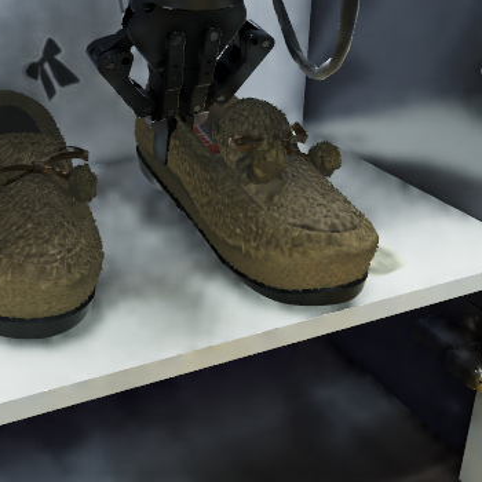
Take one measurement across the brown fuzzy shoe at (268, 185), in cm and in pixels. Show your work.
Physical size ≈ 10.0 cm
Edges: (206, 242), (317, 143)
Size in pixels = √((317 - 206)² + (242 - 143)²) = 149 px
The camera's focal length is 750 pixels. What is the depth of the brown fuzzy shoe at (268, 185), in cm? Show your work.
Depth = focal length × physical size / size in pixels = 750 × 10.0 / 149 = 50.3 cm
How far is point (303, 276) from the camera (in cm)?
44.0
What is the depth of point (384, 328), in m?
0.685
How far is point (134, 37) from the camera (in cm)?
47.4
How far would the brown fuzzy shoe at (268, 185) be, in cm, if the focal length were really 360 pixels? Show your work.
Depth = focal length × physical size / size in pixels = 360 × 10.0 / 149 = 24.2 cm
